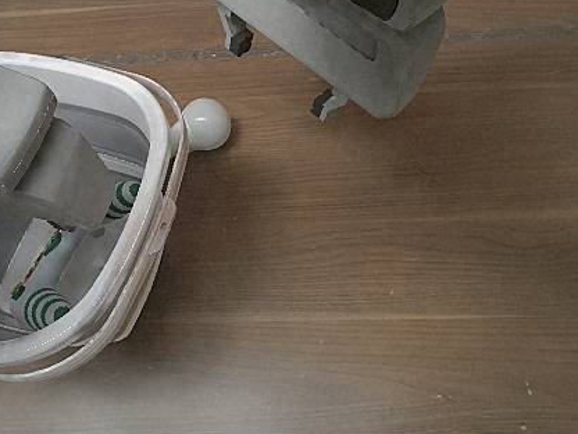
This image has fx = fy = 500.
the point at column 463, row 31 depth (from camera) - 659 mm
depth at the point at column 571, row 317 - 500 mm
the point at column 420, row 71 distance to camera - 316 mm
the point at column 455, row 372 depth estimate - 481 mm
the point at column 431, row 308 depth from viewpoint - 507 mm
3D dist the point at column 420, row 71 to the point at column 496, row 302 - 290 mm
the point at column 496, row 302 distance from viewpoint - 508 mm
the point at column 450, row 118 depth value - 601 mm
